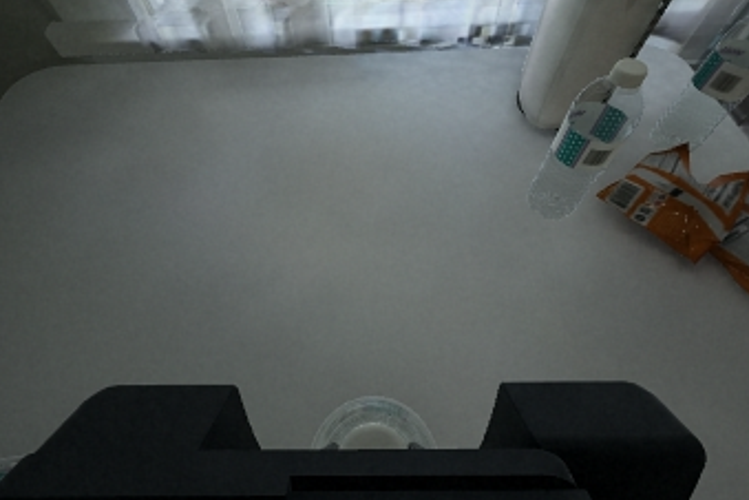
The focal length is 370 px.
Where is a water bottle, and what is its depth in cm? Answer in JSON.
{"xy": [736, 49], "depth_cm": 42.0}
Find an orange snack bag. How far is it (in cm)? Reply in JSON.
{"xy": [648, 200], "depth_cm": 45.1}
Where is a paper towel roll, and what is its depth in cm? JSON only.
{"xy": [610, 9], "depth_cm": 42.5}
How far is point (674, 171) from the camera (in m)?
0.44
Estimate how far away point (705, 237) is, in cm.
43.7
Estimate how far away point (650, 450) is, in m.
0.04
